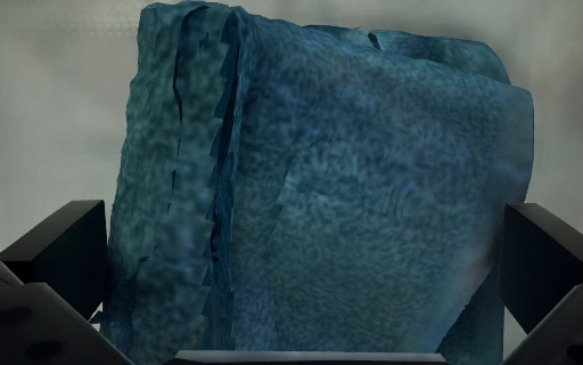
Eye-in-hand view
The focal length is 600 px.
Does the surface at (x=163, y=326) lie beyond 53 millimetres of the camera? (Y/N)
Y

How distant is the surface at (x=163, y=326) from the surface at (x=159, y=347)?
4 millimetres

What's the distance from my viewpoint to the surface at (x=172, y=334)?
108 millimetres

